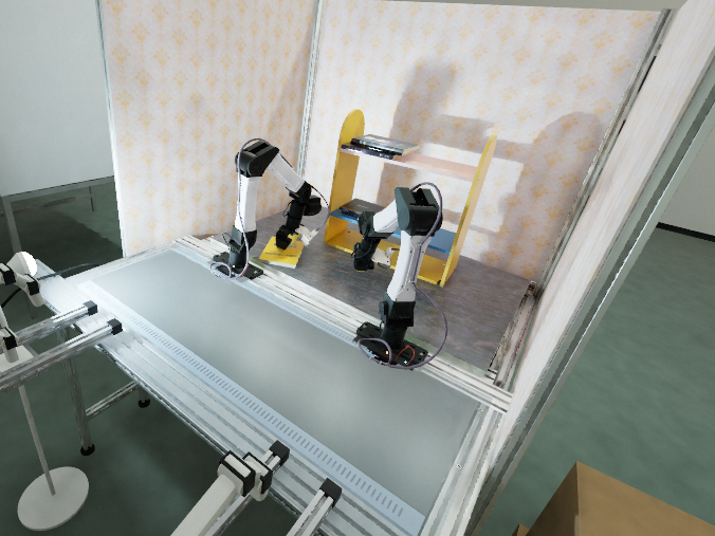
### How far into the scene is the yellow shelf located at (451, 243), counting from the camera? A rough figure will do. Spell it out.
one hundred fifty-four centimetres

### The black book located at (363, 139) — depth? A rough figure will do. Spell it out.
one hundred fifty centimetres

### depth of the point at (1, 134)
A rough figure will do. Spell it out.
one hundred fifty-three centimetres

### What distance separates the point at (565, 15) from the camera? A rough figure will do. Spell it out.
one hundred forty centimetres

### the point at (486, 266) vs the point at (226, 248), which is further away
the point at (486, 266)

